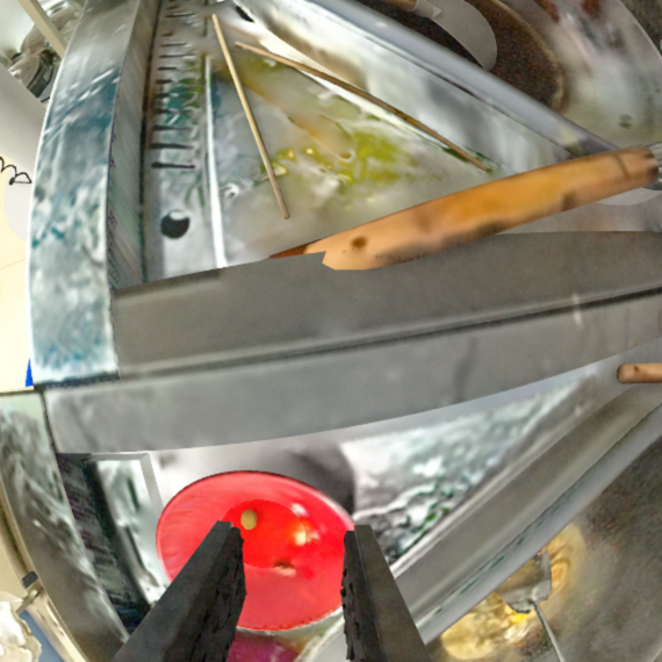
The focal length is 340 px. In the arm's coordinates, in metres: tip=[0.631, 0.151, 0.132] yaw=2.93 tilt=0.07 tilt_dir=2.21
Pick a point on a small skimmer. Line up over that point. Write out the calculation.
Small skimmer: pixel (632, 374)
Where the gripper would land: (296, 418)
Offset right in the picture ≈ 0.324 m
Offset up in the picture ≈ 0.017 m
Picture right, in the arm's axes = (cos(yaw), sin(yaw)) = (cos(2.93), sin(2.93)) = (-0.978, 0.210)
Picture up, in the arm's axes = (-sin(yaw), cos(yaw)) = (-0.210, -0.978)
Move = offset right * picture right + offset up * picture up = 0.324 * (-0.978, 0.210) + 0.017 * (-0.210, -0.978) = (-0.320, 0.051) m
Goal = tip + move = (0.631, 0.151) + (-0.320, 0.051) = (0.311, 0.202) m
Length of the move = sqrt((-0.320)^2 + 0.051^2) = 0.324 m
Lined up already (within 0.02 m)? 0.324 >= 0.02, so no
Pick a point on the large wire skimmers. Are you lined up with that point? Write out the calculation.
Large wire skimmers: pixel (558, 184)
Where the gripper would land: (296, 418)
Offset right in the picture ≈ 0.170 m
Offset up in the picture ≈ 0.157 m
Picture right, in the arm's axes = (cos(yaw), sin(yaw)) = (cos(2.93), sin(2.93)) = (-0.978, 0.210)
Picture up, in the arm's axes = (-sin(yaw), cos(yaw)) = (-0.210, -0.978)
Move = offset right * picture right + offset up * picture up = 0.170 * (-0.978, 0.210) + 0.157 * (-0.210, -0.978) = (-0.199, -0.118) m
Goal = tip + move = (0.631, 0.151) + (-0.199, -0.118) = (0.432, 0.033) m
Length of the move = sqrt((-0.199)^2 + (-0.118)^2) = 0.231 m
Lined up (within 0.02 m)? 0.231 >= 0.02, so no
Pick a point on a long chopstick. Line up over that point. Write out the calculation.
Long chopstick: pixel (266, 54)
Where the gripper would land: (296, 418)
Offset right in the picture ≈ -0.032 m
Offset up in the picture ≈ 0.315 m
Picture right, in the arm's axes = (cos(yaw), sin(yaw)) = (cos(2.93), sin(2.93)) = (-0.978, 0.210)
Picture up, in the arm's axes = (-sin(yaw), cos(yaw)) = (-0.210, -0.978)
Move = offset right * picture right + offset up * picture up = -0.032 * (-0.978, 0.210) + 0.315 * (-0.210, -0.978) = (-0.035, -0.315) m
Goal = tip + move = (0.631, 0.151) + (-0.035, -0.315) = (0.596, -0.164) m
Length of the move = sqrt((-0.035)^2 + (-0.315)^2) = 0.317 m
Lined up already (within 0.02 m)? 0.317 >= 0.02, so no
